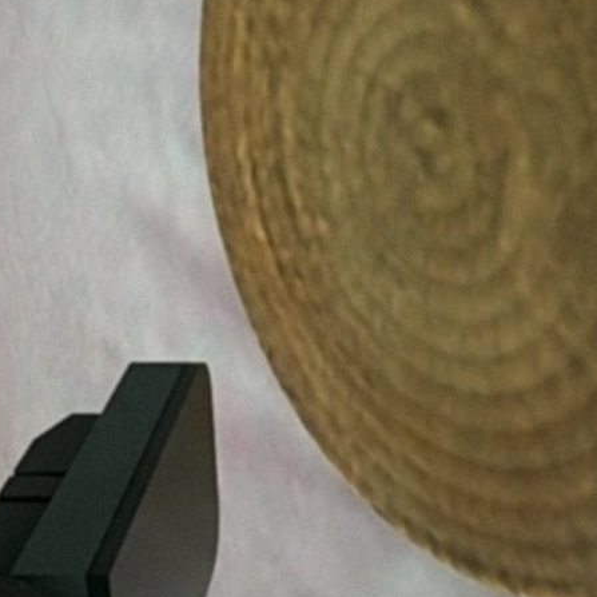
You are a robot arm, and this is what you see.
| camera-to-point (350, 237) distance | 22.6 cm |
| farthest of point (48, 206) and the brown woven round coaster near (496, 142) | Point (48, 206) |
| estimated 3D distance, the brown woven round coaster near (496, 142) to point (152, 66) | 12.1 cm |
